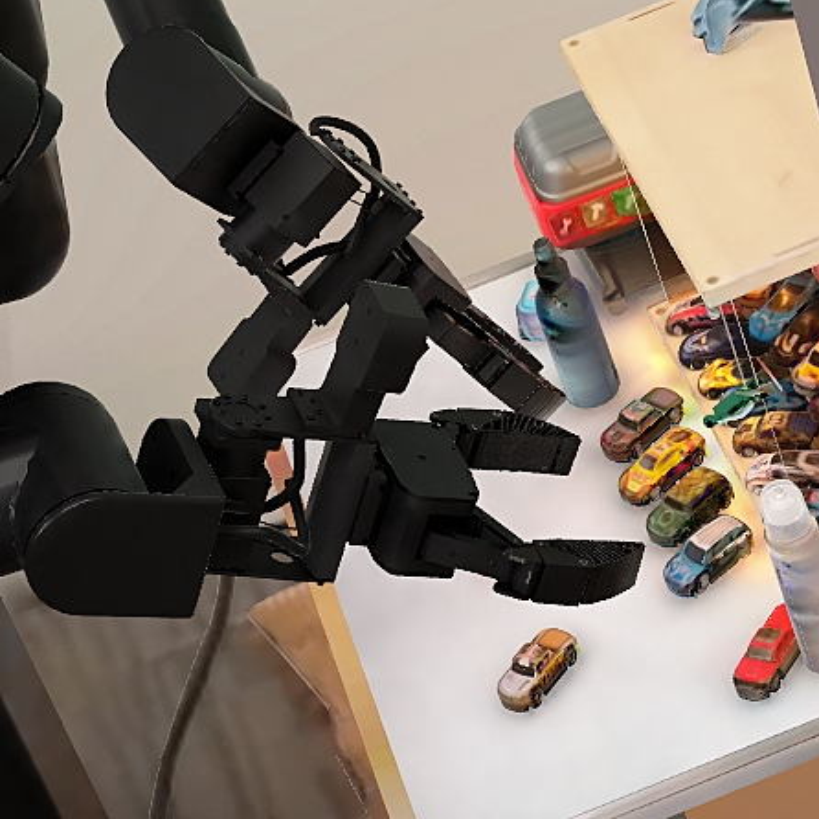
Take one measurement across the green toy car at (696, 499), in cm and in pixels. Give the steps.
Real span ≈ 6.5 cm
Opposite edges: (650, 538), (725, 476)
Span in pixels = √((725 − 650)² + (538 − 476)²) = 97 px
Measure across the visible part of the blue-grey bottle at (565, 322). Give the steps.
Real span ≈ 3.9 cm
Opposite edges: (543, 331), (596, 312)
Span in pixels = √((596 − 543)² + (331 − 312)²) = 56 px
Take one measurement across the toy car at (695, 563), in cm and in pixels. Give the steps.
Real span ≈ 6.6 cm
Opposite edges: (666, 587), (745, 524)
Span in pixels = √((745 − 666)² + (587 − 524)²) = 101 px
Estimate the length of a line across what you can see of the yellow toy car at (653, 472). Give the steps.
Real span ≈ 6.8 cm
Opposite edges: (622, 498), (699, 435)
Span in pixels = √((699 − 622)² + (498 − 435)²) = 99 px
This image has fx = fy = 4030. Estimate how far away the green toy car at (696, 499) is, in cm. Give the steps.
Distance from the camera = focal length × real span ÷ span in pixels = 4030 × 6.5 ÷ 97 = 270.1 cm
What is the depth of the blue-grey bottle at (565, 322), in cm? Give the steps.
Distance from the camera = focal length × real span ÷ span in pixels = 4030 × 3.9 ÷ 56 = 280.7 cm
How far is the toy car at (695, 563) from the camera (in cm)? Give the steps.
Distance from the camera = focal length × real span ÷ span in pixels = 4030 × 6.6 ÷ 101 = 263.3 cm
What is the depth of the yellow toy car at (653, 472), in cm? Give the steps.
Distance from the camera = focal length × real span ÷ span in pixels = 4030 × 6.8 ÷ 99 = 276.8 cm
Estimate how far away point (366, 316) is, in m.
2.178
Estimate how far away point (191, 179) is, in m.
2.548
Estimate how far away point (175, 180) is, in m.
2.540
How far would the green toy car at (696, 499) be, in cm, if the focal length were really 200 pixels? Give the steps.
Distance from the camera = focal length × real span ÷ span in pixels = 200 × 6.5 ÷ 97 = 13.4 cm
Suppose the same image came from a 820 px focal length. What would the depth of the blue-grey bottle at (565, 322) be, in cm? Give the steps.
Distance from the camera = focal length × real span ÷ span in pixels = 820 × 3.9 ÷ 56 = 57.1 cm
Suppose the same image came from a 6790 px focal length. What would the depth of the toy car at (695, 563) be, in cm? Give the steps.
Distance from the camera = focal length × real span ÷ span in pixels = 6790 × 6.6 ÷ 101 = 443.7 cm
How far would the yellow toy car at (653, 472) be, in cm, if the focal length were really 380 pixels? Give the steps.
Distance from the camera = focal length × real span ÷ span in pixels = 380 × 6.8 ÷ 99 = 26.1 cm
